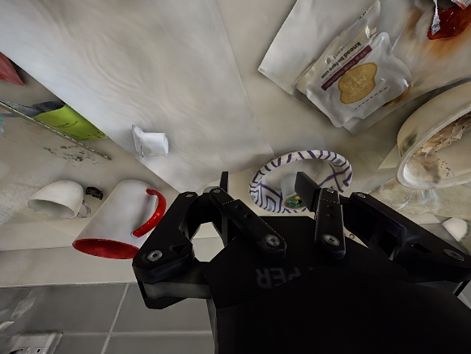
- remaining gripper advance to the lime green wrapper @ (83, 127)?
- Roughly 45 millimeters ahead of the tips.
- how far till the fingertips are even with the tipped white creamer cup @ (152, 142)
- Close to 37 millimeters.
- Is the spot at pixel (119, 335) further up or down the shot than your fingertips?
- In the shot, the spot at pixel (119, 335) appears further down.
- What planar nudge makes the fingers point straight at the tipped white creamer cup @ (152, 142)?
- Jog 125 millimeters to the left and 30 millimeters up.
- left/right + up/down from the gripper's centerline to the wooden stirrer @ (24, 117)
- Move 244 millimeters to the left and 59 millimeters up to align with the wooden stirrer @ (24, 117).
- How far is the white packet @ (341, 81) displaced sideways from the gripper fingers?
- Best guess: 80 millimeters to the right.
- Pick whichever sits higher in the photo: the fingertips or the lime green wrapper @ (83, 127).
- In the photo, the lime green wrapper @ (83, 127) appears higher than the fingertips.
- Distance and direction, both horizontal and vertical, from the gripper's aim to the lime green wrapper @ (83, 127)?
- Approximately 207 millimeters to the left and 46 millimeters up.
